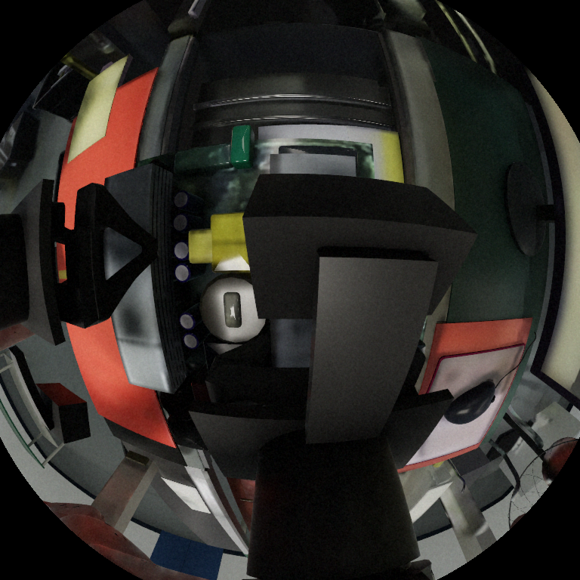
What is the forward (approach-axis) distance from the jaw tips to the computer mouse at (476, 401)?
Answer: 0.9 cm
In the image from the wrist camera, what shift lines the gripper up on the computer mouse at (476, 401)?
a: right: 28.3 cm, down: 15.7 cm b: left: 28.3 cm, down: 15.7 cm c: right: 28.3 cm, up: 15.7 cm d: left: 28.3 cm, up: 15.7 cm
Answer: a: right: 28.3 cm, down: 15.7 cm
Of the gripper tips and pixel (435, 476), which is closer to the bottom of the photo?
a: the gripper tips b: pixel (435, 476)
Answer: b: pixel (435, 476)
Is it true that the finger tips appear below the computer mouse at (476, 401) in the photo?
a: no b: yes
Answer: a: no
